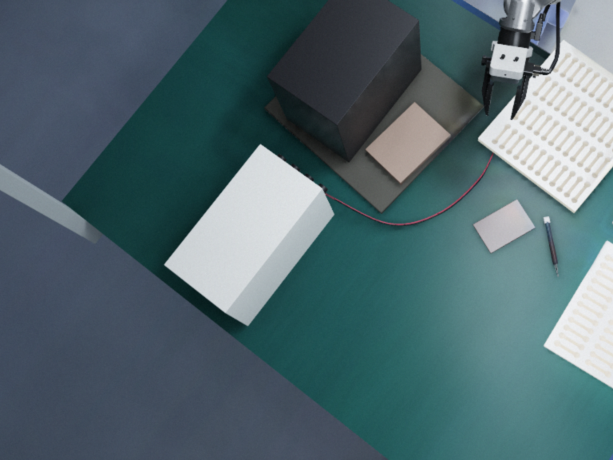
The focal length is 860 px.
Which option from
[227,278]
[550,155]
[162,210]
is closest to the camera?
[227,278]

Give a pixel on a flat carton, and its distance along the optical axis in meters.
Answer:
(408,141), 1.521 meters

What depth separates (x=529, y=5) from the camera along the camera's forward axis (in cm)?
125.8

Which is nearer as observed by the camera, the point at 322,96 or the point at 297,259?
the point at 322,96

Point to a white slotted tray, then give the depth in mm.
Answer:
(611, 323), 1417 mm

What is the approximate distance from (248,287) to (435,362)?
13.59 inches

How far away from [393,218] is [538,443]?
45.0 centimetres

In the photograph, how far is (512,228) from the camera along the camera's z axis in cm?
147.6

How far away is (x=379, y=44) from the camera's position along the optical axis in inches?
54.37

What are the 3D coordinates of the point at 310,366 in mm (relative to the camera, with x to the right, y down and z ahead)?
(6, 234, 1477)

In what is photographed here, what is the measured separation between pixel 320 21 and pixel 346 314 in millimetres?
495

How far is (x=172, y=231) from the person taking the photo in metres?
1.572

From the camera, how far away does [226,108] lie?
5.295 ft

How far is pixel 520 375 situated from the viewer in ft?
4.660

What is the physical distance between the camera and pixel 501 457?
1.395 m

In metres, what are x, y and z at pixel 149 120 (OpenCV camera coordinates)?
(-0.295, -0.207, 1.632)

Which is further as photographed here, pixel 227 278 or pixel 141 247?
pixel 141 247

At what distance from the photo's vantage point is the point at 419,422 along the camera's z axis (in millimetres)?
1427

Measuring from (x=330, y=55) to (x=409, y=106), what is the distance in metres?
0.227
